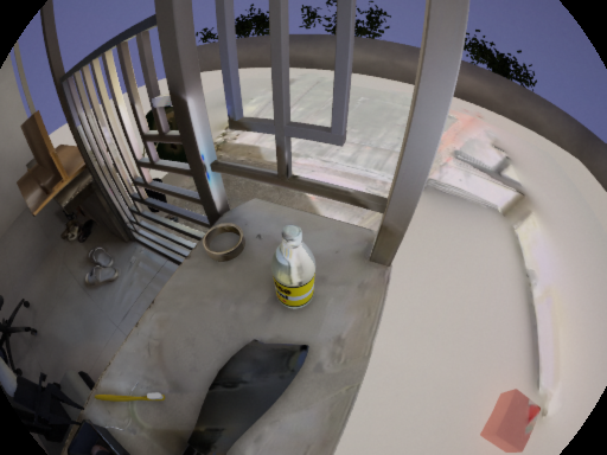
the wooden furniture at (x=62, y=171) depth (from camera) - 27.3 inches.
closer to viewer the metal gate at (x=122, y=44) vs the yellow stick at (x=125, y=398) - The yellow stick.
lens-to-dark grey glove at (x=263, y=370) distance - 12.5 inches.
